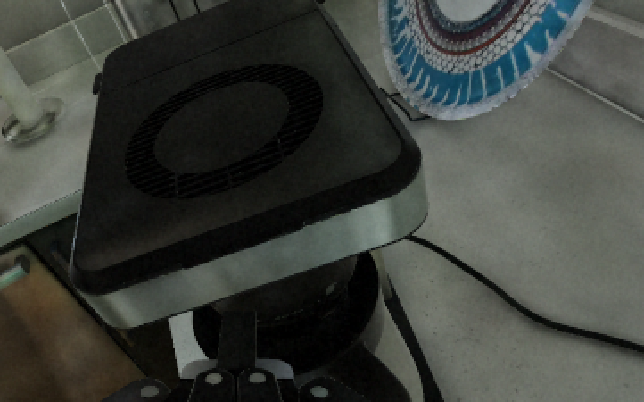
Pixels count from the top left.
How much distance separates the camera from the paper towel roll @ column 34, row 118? about 1.143 m
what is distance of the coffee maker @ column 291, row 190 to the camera about 0.226 m
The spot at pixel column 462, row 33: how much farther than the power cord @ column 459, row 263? about 0.205 m
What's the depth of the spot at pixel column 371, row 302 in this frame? about 0.332 m
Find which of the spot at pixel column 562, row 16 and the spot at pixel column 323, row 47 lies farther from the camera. the spot at pixel column 562, row 16
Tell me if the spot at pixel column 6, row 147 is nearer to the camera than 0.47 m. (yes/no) no
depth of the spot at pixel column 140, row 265 about 0.217 m
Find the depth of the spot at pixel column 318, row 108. about 0.270 m
